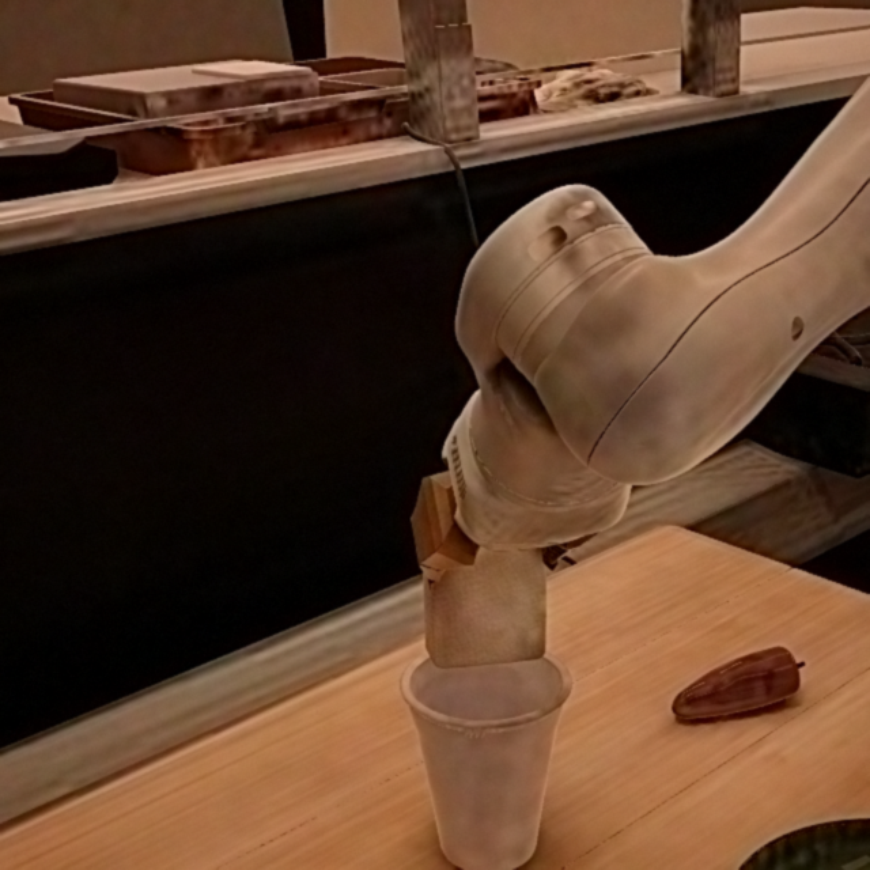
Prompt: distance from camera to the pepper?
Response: 1067 mm

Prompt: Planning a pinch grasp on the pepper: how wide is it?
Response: 39 mm

